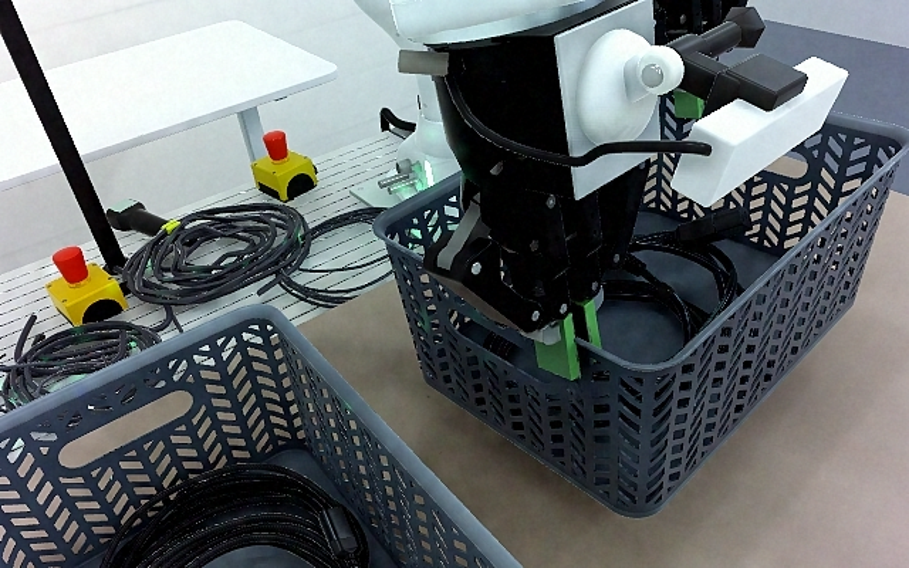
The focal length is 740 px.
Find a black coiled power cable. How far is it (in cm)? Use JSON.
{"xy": [690, 325], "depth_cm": 52.5}
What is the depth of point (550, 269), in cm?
33.2
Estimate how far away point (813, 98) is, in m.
0.241
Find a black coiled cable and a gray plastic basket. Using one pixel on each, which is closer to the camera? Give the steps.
Black coiled cable: pixel (183, 509), depth ≈ 51.2 cm
Gray plastic basket: pixel (607, 467), depth ≈ 45.3 cm
Compare the depths: 45.3 < 51.2
Closer: gray plastic basket
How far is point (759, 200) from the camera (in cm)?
78.2
